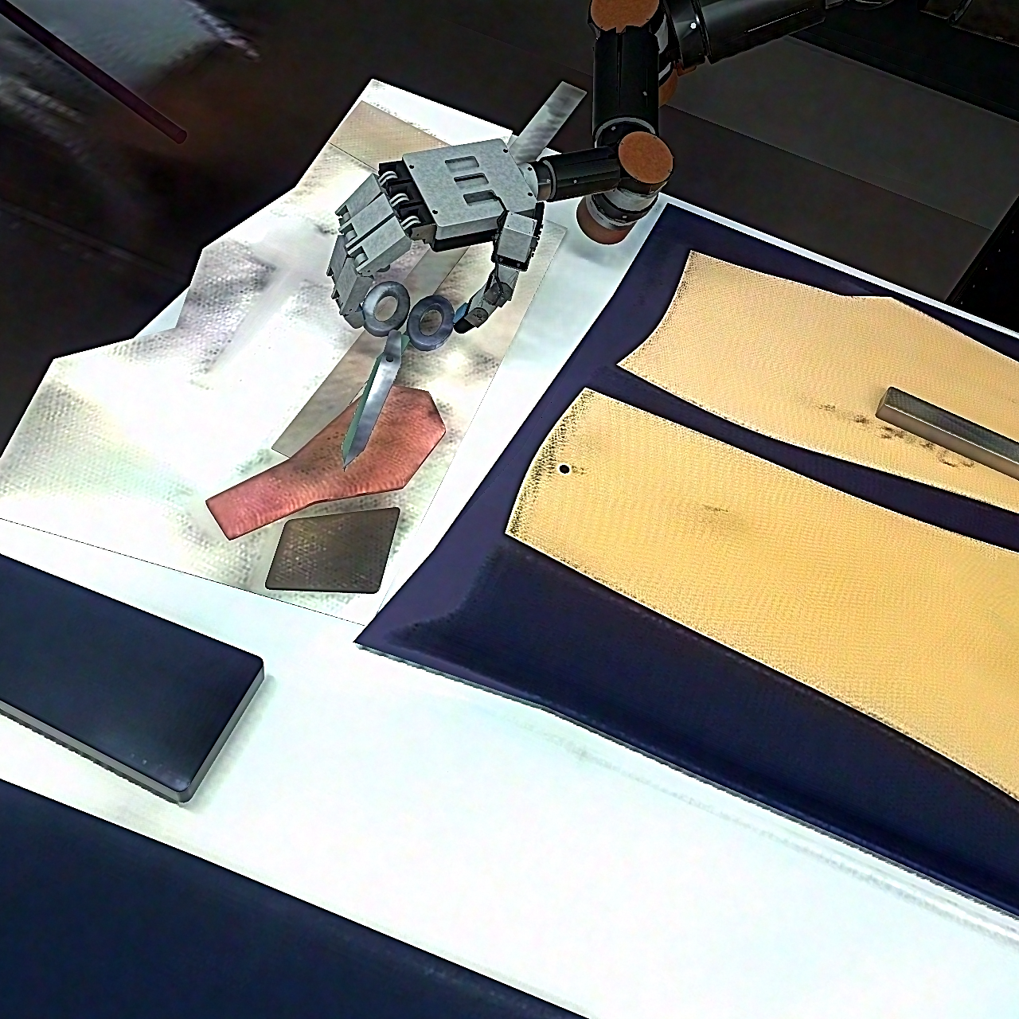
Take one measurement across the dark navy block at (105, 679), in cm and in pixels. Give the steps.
True span ≈ 13.5 cm
Endpoints: (78, 749), (135, 607)
Span in the image = √((135 − 78)² + (749 − 607)²) = 153 px
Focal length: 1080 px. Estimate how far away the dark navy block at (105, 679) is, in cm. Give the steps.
Distance = focal length × true span ÷ span in the image = 1080 × 13.5 ÷ 153 = 95.3 cm
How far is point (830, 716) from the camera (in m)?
1.078
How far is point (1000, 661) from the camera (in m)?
1.139
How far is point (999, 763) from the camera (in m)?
1.074
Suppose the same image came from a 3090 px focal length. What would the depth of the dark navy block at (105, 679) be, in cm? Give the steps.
Distance = focal length × true span ÷ span in the image = 3090 × 13.5 ÷ 153 = 272.6 cm
